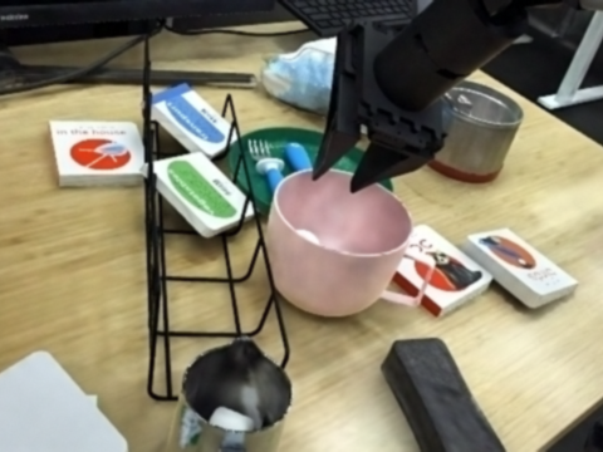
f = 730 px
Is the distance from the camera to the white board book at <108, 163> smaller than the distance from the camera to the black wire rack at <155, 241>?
No
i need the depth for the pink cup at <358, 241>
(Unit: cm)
71 cm
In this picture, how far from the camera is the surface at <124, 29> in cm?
200 cm
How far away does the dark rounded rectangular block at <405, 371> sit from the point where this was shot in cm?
58 cm
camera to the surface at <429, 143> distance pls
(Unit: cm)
56 cm
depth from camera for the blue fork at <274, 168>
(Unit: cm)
79 cm
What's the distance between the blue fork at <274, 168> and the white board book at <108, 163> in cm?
17 cm
